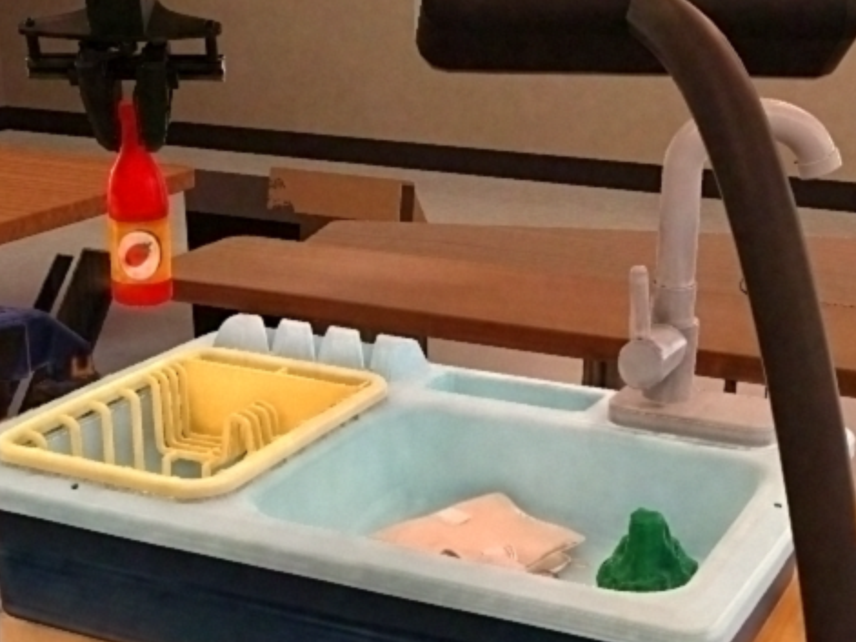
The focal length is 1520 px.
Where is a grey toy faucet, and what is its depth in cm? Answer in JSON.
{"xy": [675, 300], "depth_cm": 76.4}
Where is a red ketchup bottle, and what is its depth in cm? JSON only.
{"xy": [140, 260], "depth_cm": 82.1}
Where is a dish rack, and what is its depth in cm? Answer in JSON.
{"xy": [271, 421], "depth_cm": 82.7}
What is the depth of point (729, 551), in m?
0.64
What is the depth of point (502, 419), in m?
0.80
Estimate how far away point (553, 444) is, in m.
0.79
